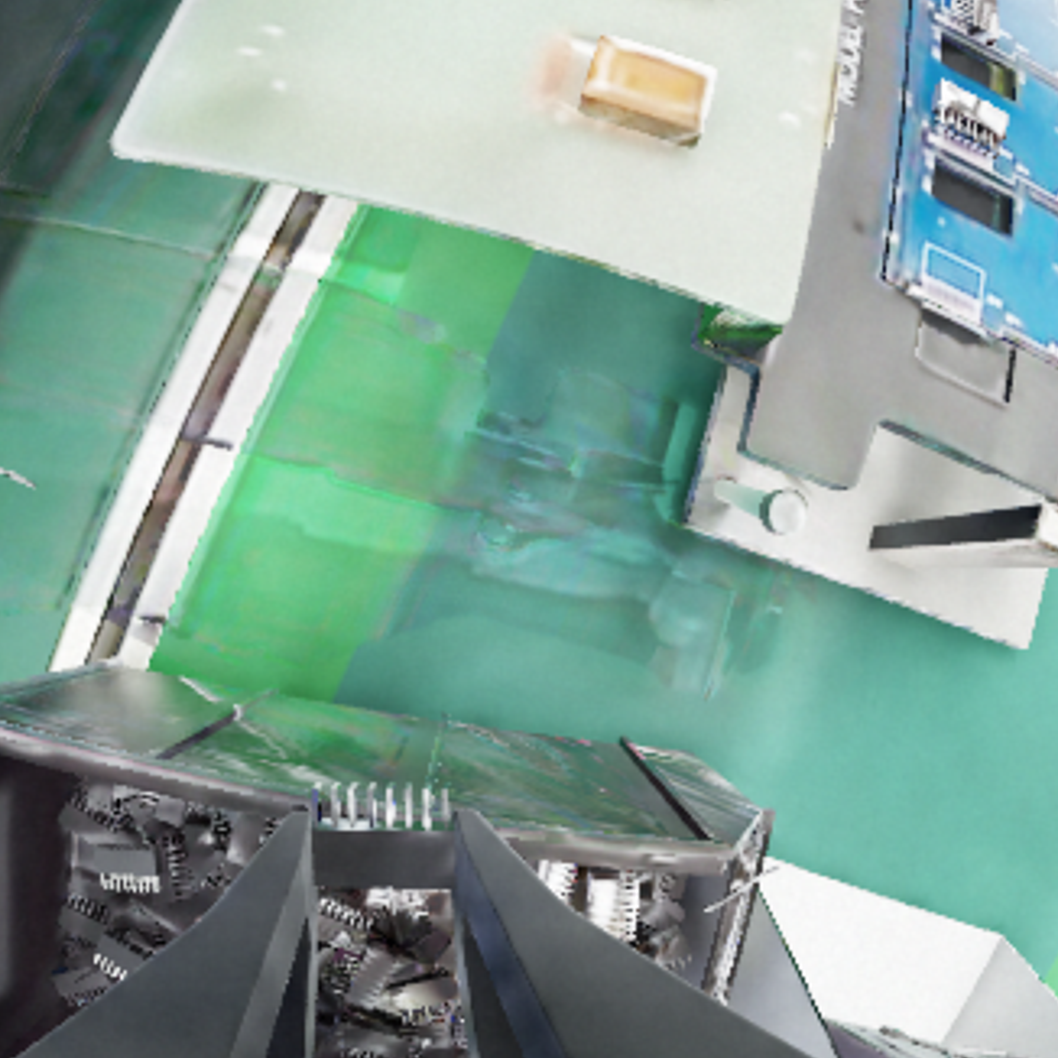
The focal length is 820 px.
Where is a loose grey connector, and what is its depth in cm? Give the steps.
Location: (384, 858)
Opposite edges: (312, 835), (454, 835)
Size in pixels = 454 - 312 = 142 px
Real size ~ 1.9 cm
Depth = focal length * real size / size in pixels = 820 * 1.9 / 142 = 11.0 cm
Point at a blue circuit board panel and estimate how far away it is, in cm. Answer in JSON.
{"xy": [1030, 287], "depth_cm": 15.5}
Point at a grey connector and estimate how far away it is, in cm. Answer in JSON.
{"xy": [105, 855], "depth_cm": 22.5}
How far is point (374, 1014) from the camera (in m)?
0.231
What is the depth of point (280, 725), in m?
0.231
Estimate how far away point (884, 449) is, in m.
0.256
